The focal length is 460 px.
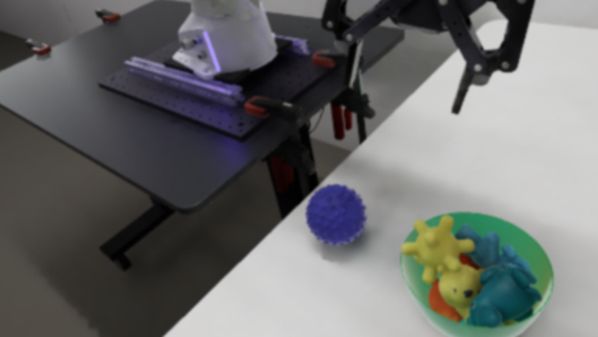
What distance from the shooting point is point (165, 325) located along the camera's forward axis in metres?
1.35

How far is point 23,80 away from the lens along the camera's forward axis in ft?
3.58

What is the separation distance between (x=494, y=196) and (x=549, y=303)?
7.07 inches

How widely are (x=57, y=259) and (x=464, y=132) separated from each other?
1.46 m

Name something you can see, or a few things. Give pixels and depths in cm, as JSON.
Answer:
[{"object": "dark teal toy", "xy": [489, 304], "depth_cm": 46.9}, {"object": "purple ball", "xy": [340, 224], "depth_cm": 61.5}, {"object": "yellow microbe-shaped toy", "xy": [428, 246], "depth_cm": 51.5}]

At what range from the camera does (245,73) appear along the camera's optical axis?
0.81 m

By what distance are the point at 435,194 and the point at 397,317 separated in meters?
0.22

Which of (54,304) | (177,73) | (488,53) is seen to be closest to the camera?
(488,53)

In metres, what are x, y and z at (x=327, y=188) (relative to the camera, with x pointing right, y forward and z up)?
(0.039, 0.638, -0.027)

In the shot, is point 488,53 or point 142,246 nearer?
point 488,53

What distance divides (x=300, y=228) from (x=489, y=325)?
31.5cm

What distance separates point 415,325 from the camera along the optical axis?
557mm

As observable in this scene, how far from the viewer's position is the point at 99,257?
1608 mm

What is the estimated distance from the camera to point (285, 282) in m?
0.64

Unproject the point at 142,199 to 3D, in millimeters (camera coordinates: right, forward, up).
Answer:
(-617, 1814, -118)

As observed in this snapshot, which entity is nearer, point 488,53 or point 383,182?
point 488,53

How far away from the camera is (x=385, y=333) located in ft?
1.82

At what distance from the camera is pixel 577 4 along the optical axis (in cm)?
101.3
